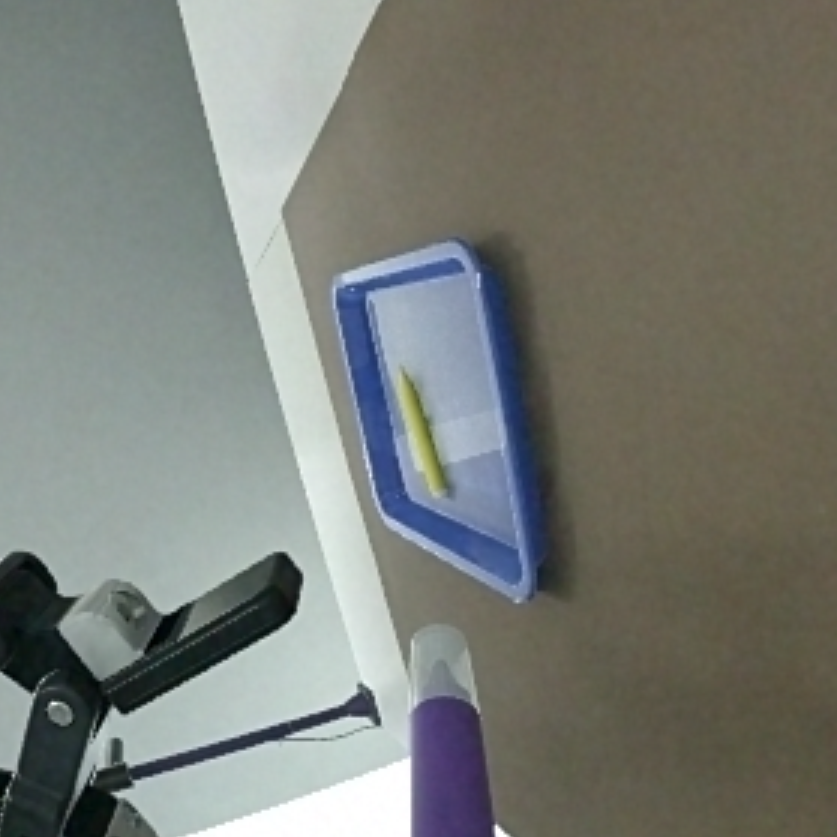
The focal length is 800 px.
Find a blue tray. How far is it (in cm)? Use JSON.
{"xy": [394, 307], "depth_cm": 71.9}
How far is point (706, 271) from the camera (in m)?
0.345
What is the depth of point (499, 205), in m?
0.501
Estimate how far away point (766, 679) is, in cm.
37.7
